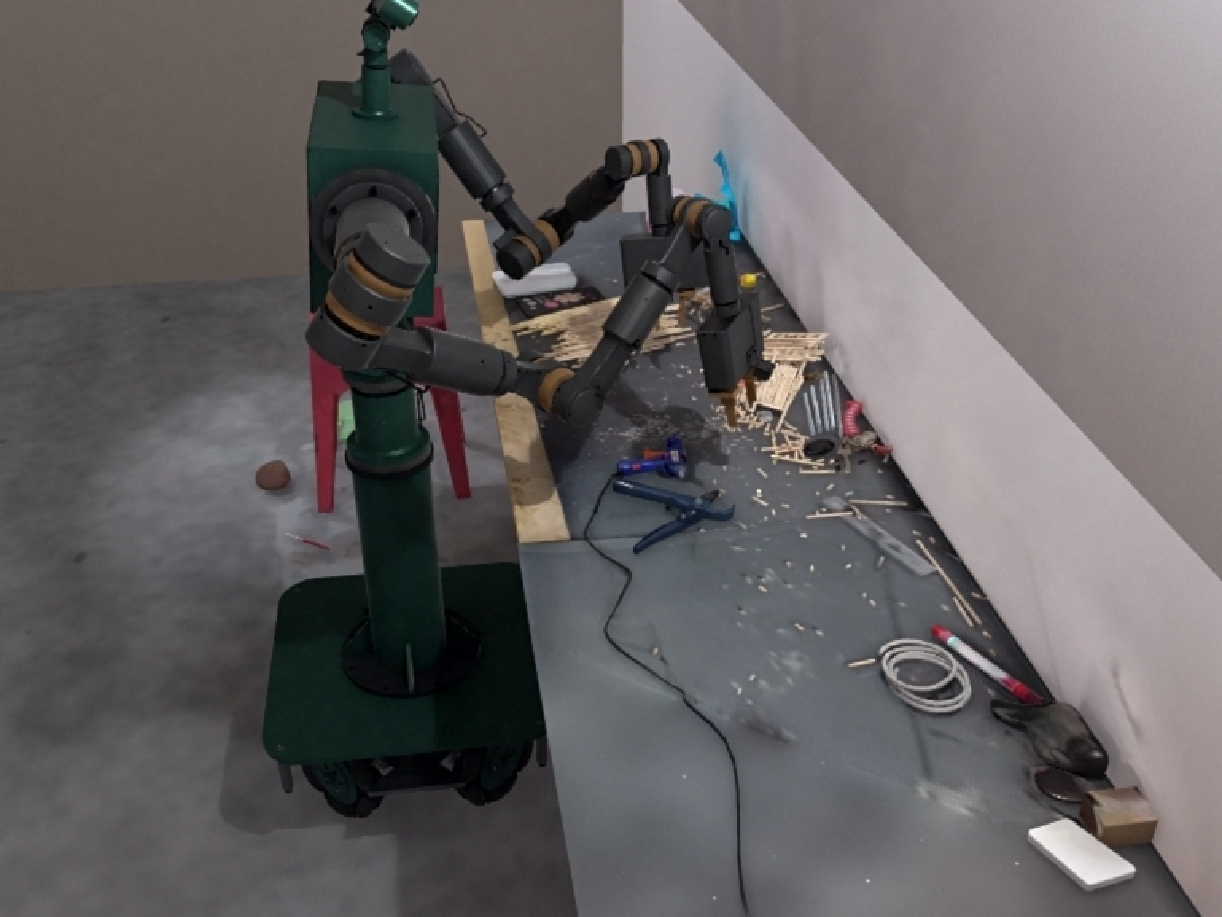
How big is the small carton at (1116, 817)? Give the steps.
True size ≈ 7.4 cm
Edges: (1082, 821), (1153, 813)
Apparent size = √((1153 − 1082)² + (821 − 813)²) = 71 px
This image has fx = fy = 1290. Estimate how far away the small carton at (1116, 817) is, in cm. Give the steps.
Distance from the camera = focal length × true size ÷ apparent size = 1290 × 7.4 ÷ 71 = 134.5 cm
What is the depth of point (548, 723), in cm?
156.0
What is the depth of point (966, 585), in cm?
178.9
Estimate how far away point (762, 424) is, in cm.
215.6
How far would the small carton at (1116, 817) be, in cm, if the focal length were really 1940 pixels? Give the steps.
Distance from the camera = focal length × true size ÷ apparent size = 1940 × 7.4 ÷ 71 = 202.2 cm
